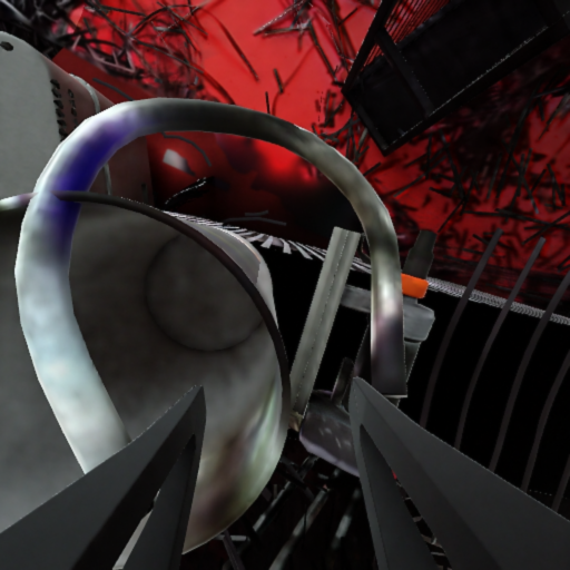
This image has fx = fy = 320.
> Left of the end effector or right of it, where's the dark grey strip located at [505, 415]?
right
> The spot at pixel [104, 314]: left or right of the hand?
left
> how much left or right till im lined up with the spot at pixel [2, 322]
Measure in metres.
left 0.127 m
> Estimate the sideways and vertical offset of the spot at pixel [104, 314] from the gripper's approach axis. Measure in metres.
left 0.125 m, then down 0.036 m
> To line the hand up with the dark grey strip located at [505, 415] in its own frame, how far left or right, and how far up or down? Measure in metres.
right 0.233 m, then down 0.180 m
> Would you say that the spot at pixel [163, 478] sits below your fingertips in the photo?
yes
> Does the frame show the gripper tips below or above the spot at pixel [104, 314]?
below
